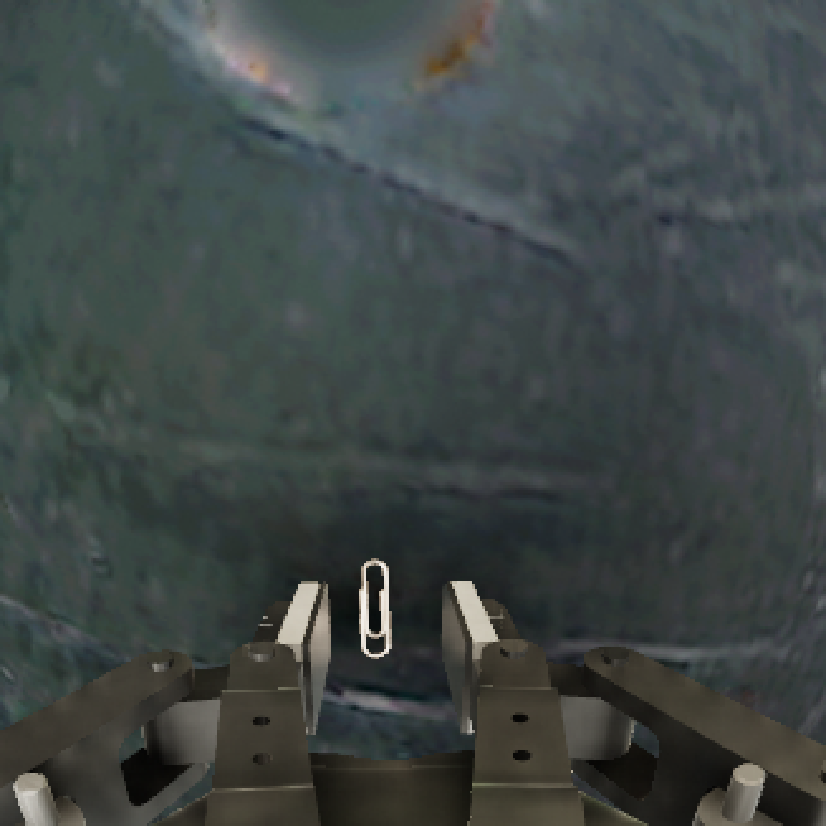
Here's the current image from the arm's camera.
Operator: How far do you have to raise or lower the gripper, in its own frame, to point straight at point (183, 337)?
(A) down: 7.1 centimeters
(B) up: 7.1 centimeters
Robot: B
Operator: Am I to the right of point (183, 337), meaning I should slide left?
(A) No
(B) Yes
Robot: B
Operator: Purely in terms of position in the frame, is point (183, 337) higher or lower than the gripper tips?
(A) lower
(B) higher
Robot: B
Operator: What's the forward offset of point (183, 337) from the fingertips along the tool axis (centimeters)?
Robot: 1.5 centimeters.
